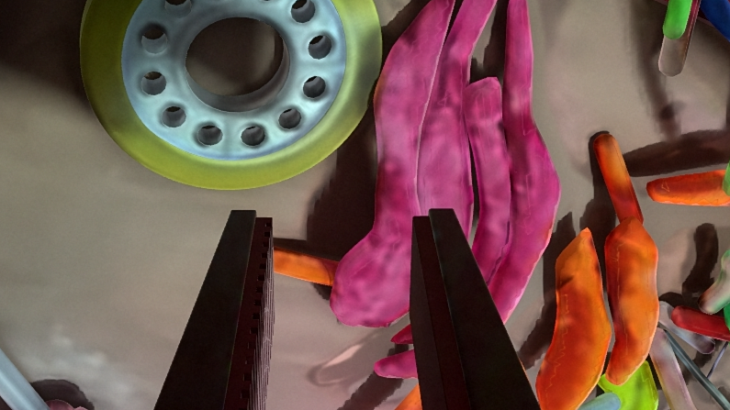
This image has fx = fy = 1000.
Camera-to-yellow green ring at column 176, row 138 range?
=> 0.230 metres
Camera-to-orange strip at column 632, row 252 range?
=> 0.272 metres
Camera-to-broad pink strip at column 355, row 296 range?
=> 0.257 metres
